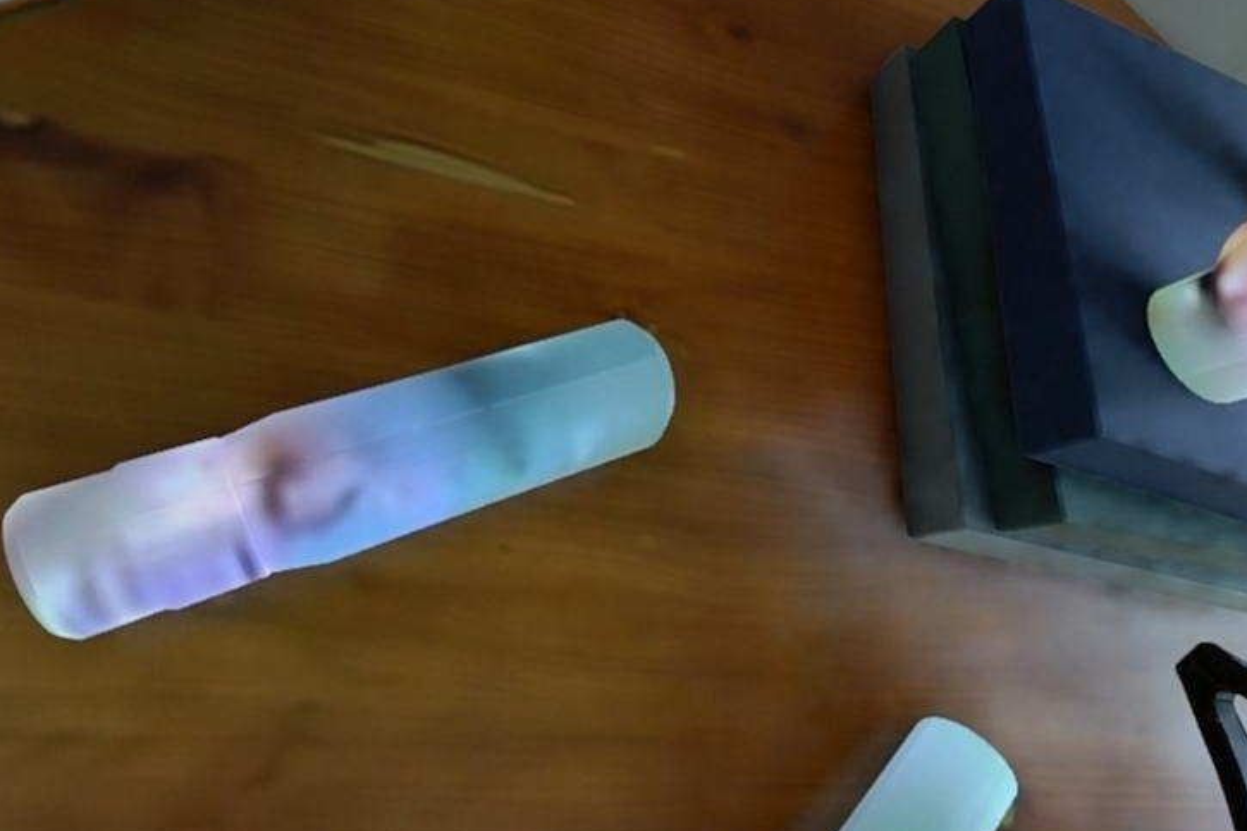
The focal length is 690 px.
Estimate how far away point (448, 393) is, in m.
0.178
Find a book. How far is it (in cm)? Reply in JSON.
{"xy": [931, 489], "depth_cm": 24.8}
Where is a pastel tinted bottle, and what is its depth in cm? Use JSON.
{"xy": [124, 553], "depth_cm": 14.4}
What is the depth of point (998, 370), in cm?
24.5
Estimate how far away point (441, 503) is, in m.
0.178
